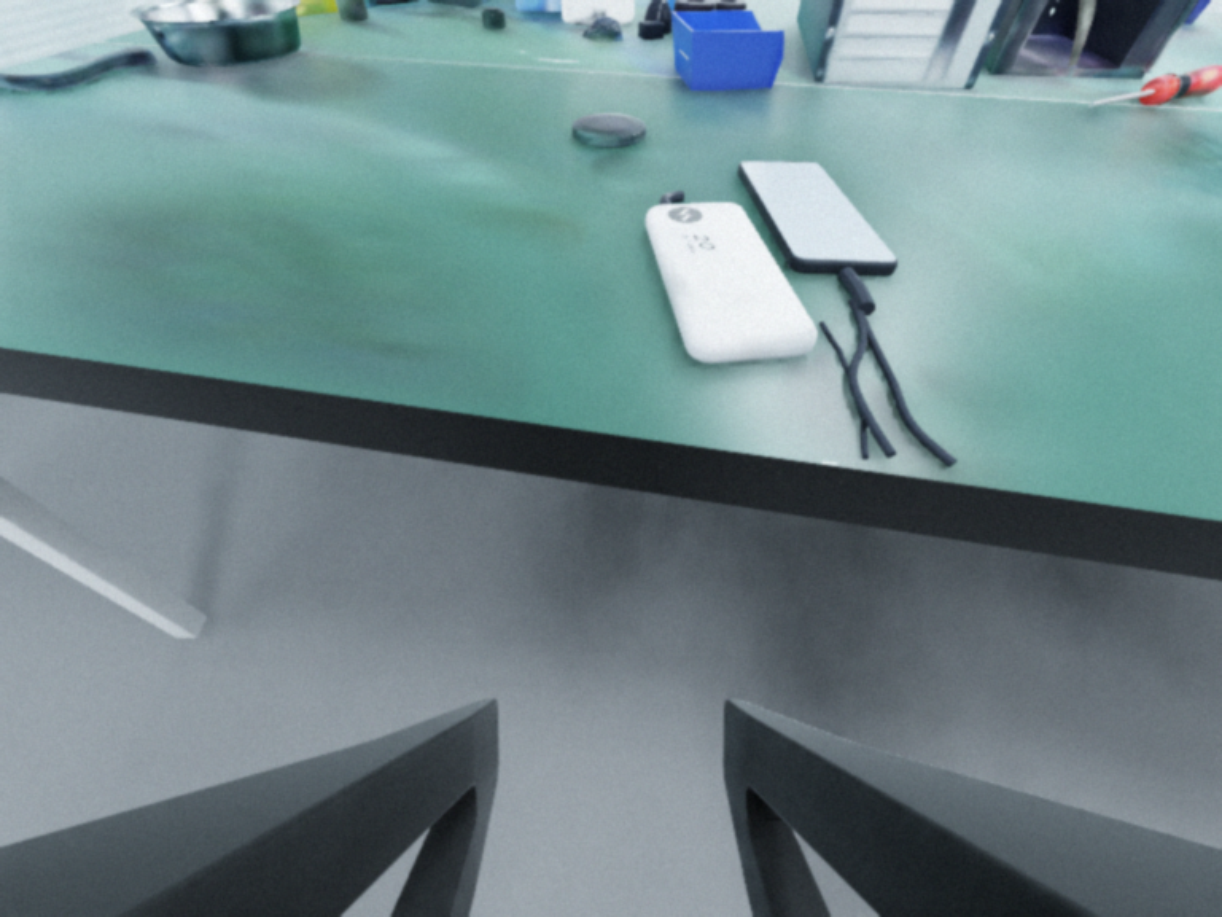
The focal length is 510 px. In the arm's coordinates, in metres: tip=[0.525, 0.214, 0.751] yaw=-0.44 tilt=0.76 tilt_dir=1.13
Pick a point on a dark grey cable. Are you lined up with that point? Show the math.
Dark grey cable: pixel (861, 296)
Where the gripper would land if it went straight down: (608, 860)
Offset right in the picture ≈ 0.145 m
Offset up in the picture ≈ 0.239 m
Picture right, in the arm's axes = (cos(yaw), sin(yaw)) = (cos(-0.44), sin(-0.44)) = (0.905, -0.426)
Picture up, in the arm's axes = (-sin(yaw), cos(yaw)) = (0.426, 0.905)
Move = offset right · picture right + offset up · picture up = 0.145 · (0.905, -0.426) + 0.239 · (0.426, 0.905) = (0.233, 0.155) m
New position = tip + move = (0.525, 0.214) + (0.233, 0.155) = (0.758, 0.369) m
Distance to move = √(0.233² + 0.155²) = 0.280 m
Lined up (within 0.02 m)? 0.280 ≥ 0.02, so no
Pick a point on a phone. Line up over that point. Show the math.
Phone: pixel (837, 241)
Where the gripper would land if it went straight down: (608, 860)
Offset right in the picture ≈ 0.149 m
Offset up in the picture ≈ 0.305 m
Picture right, in the arm's axes = (cos(yaw), sin(yaw)) = (cos(-0.44), sin(-0.44)) = (0.905, -0.426)
Picture up, in the arm's axes = (-sin(yaw), cos(yaw)) = (0.426, 0.905)
Move = offset right · picture right + offset up · picture up = 0.149 · (0.905, -0.426) + 0.305 · (0.426, 0.905) = (0.265, 0.213) m
New position = tip + move = (0.525, 0.214) + (0.265, 0.213) = (0.790, 0.427) m
Distance to move = √(0.265² + 0.213²) = 0.340 m
Lined up before moving (within 0.02 m)? 0.340 ≥ 0.02, so no
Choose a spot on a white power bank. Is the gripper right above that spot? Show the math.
White power bank: pixel (721, 265)
Where the gripper would land if it went straight down: (608, 860)
Offset right in the picture ≈ 0.066 m
Offset up in the picture ≈ 0.262 m
Picture right, in the arm's axes = (cos(yaw), sin(yaw)) = (cos(-0.44), sin(-0.44)) = (0.905, -0.426)
Picture up, in the arm's axes = (-sin(yaw), cos(yaw)) = (0.426, 0.905)
Move = offset right · picture right + offset up · picture up = 0.066 · (0.905, -0.426) + 0.262 · (0.426, 0.905) = (0.171, 0.209) m
New position = tip + move = (0.525, 0.214) + (0.171, 0.209) = (0.696, 0.423) m
Distance to move = √(0.171² + 0.209²) = 0.270 m
Lined up (within 0.02 m)? 0.270 ≥ 0.02, so no
